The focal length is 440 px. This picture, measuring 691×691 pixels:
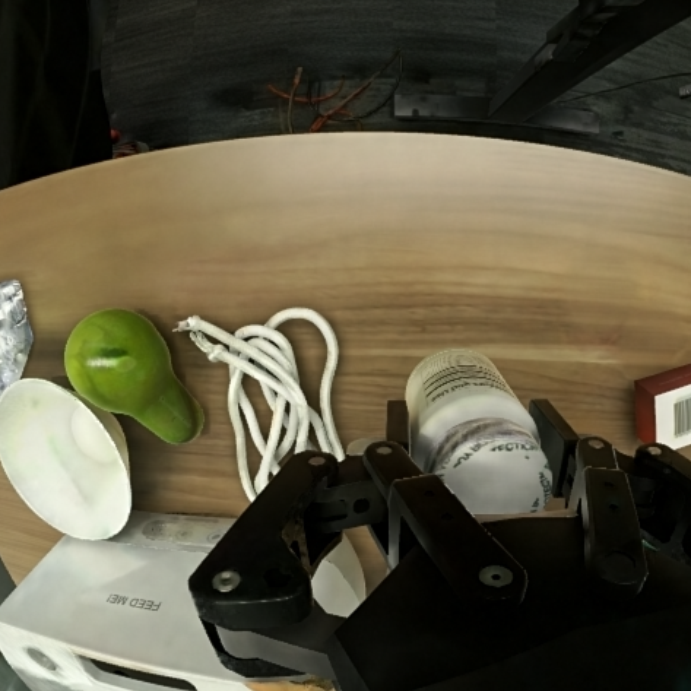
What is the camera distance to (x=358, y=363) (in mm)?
266

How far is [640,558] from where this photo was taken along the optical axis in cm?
6.3

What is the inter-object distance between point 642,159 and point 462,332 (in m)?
1.347

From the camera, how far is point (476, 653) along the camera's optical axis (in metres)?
0.056

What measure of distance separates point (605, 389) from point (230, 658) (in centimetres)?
27.1

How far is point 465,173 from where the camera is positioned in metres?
0.230

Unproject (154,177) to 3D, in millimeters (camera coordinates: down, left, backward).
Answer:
(-104, 118, -244)

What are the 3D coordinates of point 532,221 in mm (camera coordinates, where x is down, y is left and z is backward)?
(-73, -105, -233)

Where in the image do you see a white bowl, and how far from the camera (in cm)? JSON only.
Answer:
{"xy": [78, 495], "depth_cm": 28.3}

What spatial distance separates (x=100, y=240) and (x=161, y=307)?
0.210 feet

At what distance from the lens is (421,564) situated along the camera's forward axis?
0.260 feet

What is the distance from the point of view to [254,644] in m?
0.071

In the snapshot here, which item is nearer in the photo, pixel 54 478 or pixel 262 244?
pixel 262 244

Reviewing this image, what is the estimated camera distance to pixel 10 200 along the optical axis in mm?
253

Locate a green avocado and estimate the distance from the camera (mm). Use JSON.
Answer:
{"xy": [142, 376], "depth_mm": 233}

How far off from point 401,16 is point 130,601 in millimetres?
1443

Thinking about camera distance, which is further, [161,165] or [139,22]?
[139,22]

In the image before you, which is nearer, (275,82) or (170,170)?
(170,170)

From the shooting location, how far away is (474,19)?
1049 millimetres
